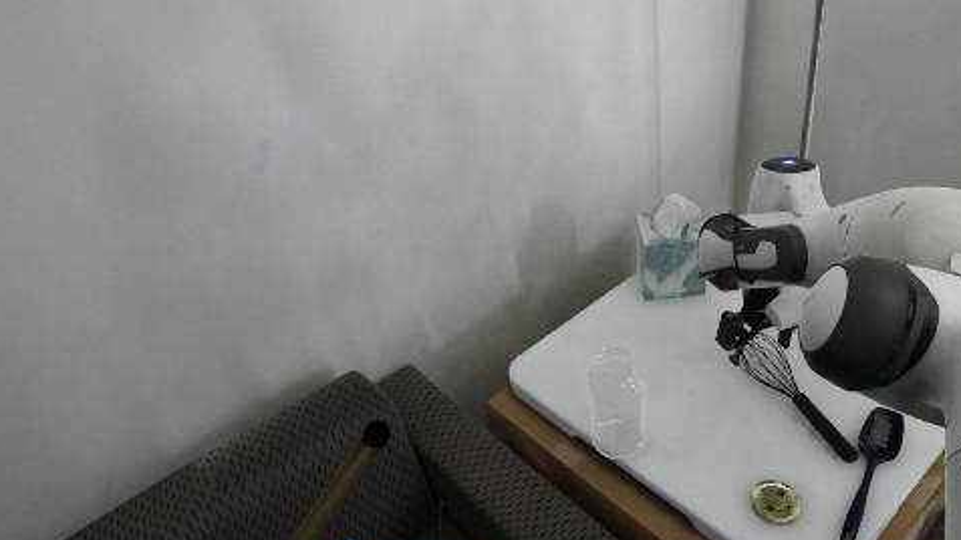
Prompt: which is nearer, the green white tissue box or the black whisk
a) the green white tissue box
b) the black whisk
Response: b) the black whisk

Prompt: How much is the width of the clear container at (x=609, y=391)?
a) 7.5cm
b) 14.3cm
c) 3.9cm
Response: a) 7.5cm

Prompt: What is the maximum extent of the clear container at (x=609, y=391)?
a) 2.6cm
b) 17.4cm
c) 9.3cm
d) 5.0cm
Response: b) 17.4cm

